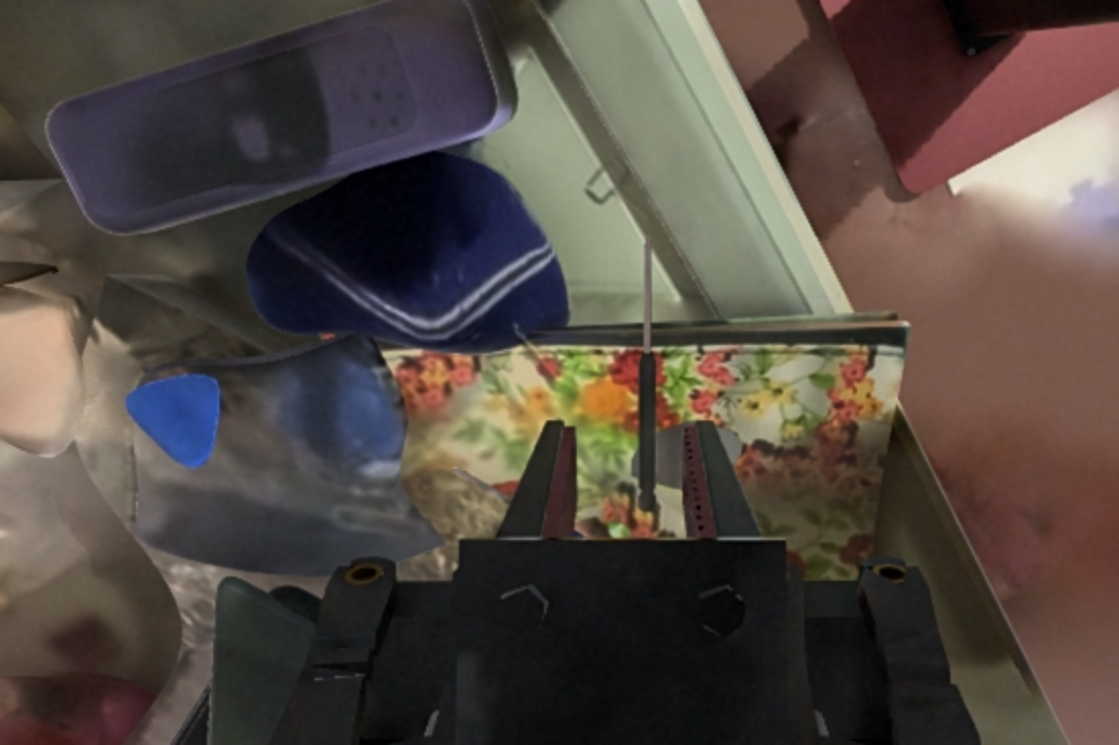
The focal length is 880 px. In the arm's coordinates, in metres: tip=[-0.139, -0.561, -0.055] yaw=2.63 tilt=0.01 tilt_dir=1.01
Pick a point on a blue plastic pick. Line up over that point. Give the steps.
Blue plastic pick: at (185, 433)
Going straight down, the gripper lands at: (630, 412)
Offset right in the image: about -0.118 m
Offset up in the image: about 0.002 m
Image right, in the arm's axes = (cos(yaw), sin(yaw)) = (cos(2.63), sin(2.63)) = (-0.872, 0.490)
Image up, in the arm's axes = (-sin(yaw), cos(yaw)) = (-0.490, -0.872)
Move = offset right * image right + offset up * image up = -0.118 * (-0.872, 0.490) + 0.002 * (-0.490, -0.872) = (0.102, -0.060) m
New position = tip + move = (-0.139, -0.561) + (0.102, -0.060) = (-0.037, -0.621) m
Distance to move = sqrt(0.102^2 + (-0.060)^2) = 0.118 m
Lined up before the move (within 0.02 m)? 0.118 >= 0.02, so no
